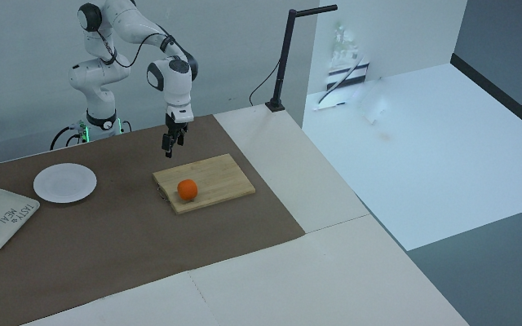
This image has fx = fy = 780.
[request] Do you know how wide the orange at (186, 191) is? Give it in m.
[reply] 0.07 m
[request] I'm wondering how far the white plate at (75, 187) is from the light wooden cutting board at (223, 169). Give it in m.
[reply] 0.56 m
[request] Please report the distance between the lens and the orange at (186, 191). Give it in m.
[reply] 2.80 m
